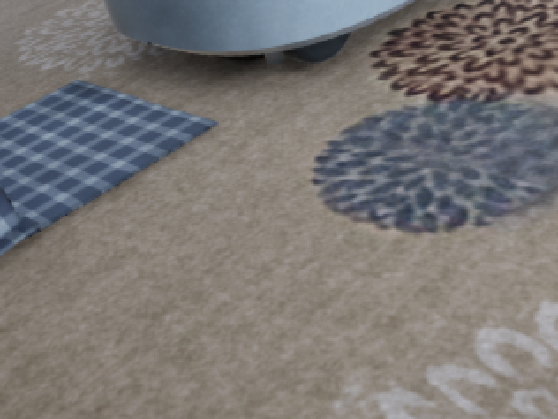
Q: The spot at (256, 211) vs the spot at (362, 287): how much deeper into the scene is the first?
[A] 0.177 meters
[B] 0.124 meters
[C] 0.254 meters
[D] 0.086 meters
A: B
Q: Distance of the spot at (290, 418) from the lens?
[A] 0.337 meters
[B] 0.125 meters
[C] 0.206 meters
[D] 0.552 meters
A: D
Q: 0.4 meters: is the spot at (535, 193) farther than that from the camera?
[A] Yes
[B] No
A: A
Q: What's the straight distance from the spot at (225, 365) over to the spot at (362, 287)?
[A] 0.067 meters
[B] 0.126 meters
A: B
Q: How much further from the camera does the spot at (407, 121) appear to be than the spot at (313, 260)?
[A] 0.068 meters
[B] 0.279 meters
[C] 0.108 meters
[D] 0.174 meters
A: D
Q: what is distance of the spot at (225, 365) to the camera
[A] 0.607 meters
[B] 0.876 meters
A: A
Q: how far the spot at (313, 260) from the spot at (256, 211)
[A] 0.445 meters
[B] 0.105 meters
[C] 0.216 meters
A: B
